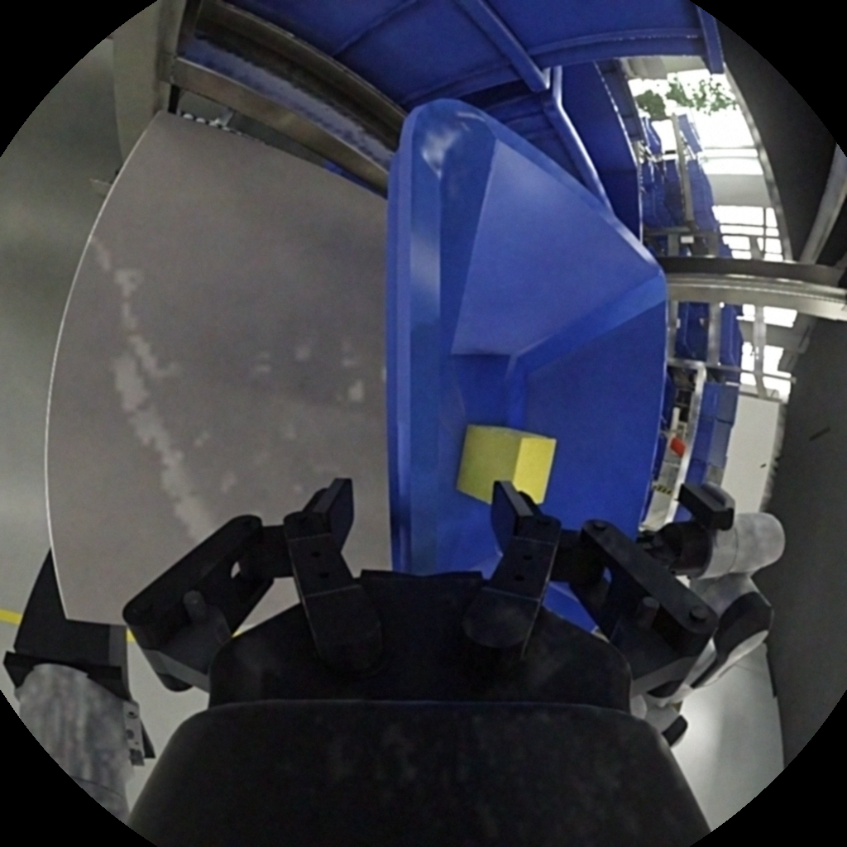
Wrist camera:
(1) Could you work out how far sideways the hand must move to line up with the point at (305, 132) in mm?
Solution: 114 millimeters to the left
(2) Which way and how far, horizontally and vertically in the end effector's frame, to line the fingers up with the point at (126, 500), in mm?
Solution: 275 millimeters to the left, then 54 millimeters down
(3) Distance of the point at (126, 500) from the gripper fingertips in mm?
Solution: about 290 millimeters
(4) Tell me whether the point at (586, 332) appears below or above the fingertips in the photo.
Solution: above
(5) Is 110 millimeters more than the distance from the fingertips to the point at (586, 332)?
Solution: nope
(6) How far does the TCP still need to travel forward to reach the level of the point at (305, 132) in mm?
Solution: about 152 millimeters
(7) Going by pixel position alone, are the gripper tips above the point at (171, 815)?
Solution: yep
